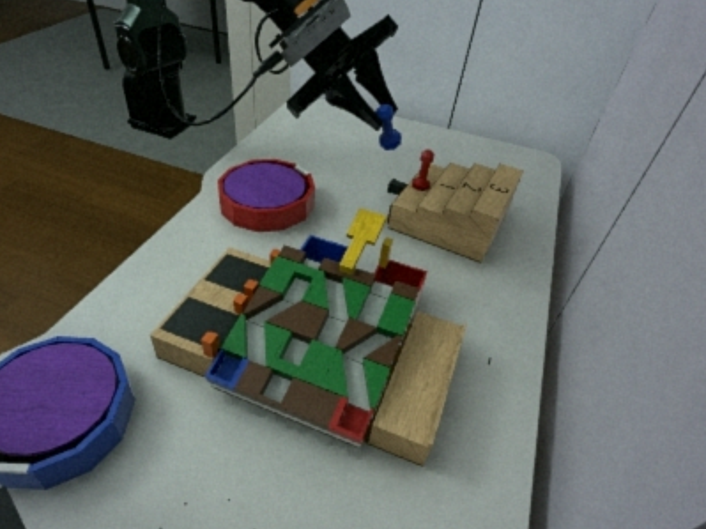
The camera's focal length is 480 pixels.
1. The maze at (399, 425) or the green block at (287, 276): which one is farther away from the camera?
the green block
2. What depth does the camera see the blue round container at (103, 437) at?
~43.2 centimeters
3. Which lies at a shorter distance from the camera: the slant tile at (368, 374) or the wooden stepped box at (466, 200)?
the slant tile
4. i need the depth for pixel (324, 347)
~50.2 centimeters
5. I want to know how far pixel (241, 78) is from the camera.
~192.9 centimeters
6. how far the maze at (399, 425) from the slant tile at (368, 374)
~5.8 centimeters
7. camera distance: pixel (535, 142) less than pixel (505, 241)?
no
